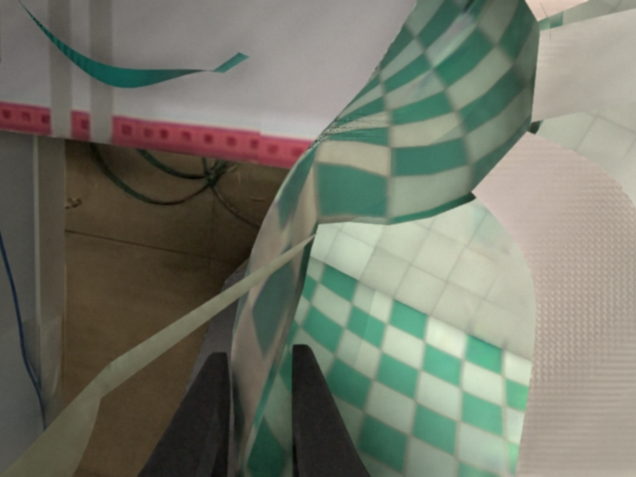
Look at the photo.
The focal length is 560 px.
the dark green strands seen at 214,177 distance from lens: 1.04 m.
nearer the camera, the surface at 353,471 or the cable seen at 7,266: The surface at 353,471.
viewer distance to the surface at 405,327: 0.20 m.
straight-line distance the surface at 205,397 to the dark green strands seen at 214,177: 0.97 m.
